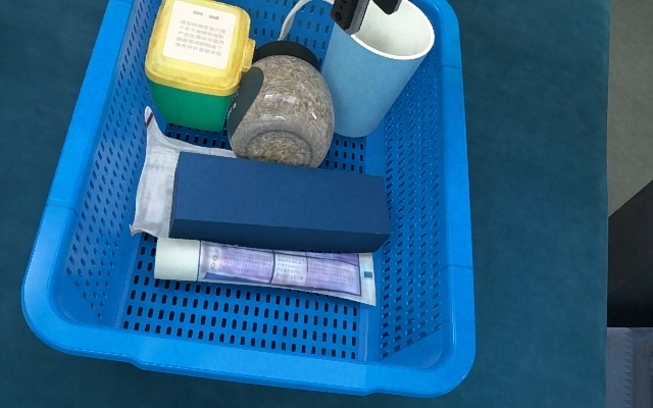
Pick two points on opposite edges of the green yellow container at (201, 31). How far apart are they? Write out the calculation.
True size ~ 7.3 cm
Opposite edges: (147, 50), (241, 74)
Size in pixels = sqrt((241 - 147)**2 + (74 - 50)**2) = 97 px
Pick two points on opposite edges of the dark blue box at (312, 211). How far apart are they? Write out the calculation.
True size ~ 16.4 cm
Opposite edges: (172, 194), (389, 221)
Size in pixels = sqrt((389 - 172)**2 + (221 - 194)**2) = 219 px
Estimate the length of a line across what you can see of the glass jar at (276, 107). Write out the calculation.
True size ~ 8.1 cm
Opposite edges: (229, 102), (334, 115)
Size in pixels = sqrt((334 - 229)**2 + (115 - 102)**2) = 106 px
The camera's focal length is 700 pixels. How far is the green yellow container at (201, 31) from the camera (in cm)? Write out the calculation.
Depth = focal length * true size / size in pixels = 700 * 7.3 / 97 = 52.7 cm
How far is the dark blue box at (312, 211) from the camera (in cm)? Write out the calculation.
Depth = focal length * true size / size in pixels = 700 * 16.4 / 219 = 52.4 cm
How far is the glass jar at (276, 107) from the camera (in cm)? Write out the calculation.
Depth = focal length * true size / size in pixels = 700 * 8.1 / 106 = 53.5 cm
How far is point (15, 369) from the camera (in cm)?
46.2
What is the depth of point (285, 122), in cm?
50.8
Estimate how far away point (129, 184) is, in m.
0.517
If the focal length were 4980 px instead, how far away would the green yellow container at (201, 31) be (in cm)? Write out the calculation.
Depth = focal length * true size / size in pixels = 4980 * 7.3 / 97 = 374.8 cm
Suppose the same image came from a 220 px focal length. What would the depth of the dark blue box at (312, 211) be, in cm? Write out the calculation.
Depth = focal length * true size / size in pixels = 220 * 16.4 / 219 = 16.5 cm
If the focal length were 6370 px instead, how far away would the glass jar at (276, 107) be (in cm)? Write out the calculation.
Depth = focal length * true size / size in pixels = 6370 * 8.1 / 106 = 486.8 cm
